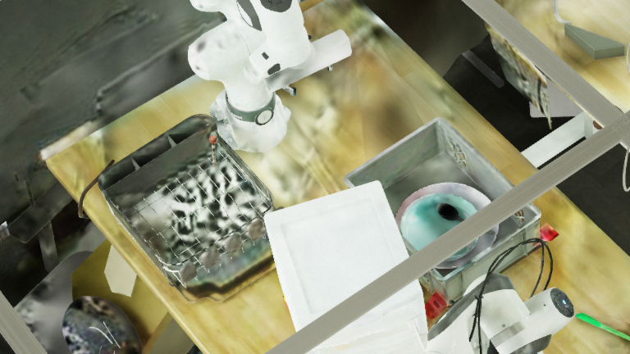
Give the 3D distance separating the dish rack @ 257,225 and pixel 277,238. 26 centimeters
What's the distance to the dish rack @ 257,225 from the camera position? 434 centimeters
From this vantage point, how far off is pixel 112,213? 452 centimeters
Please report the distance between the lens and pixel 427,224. 443 centimeters
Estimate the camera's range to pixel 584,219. 439 centimeters
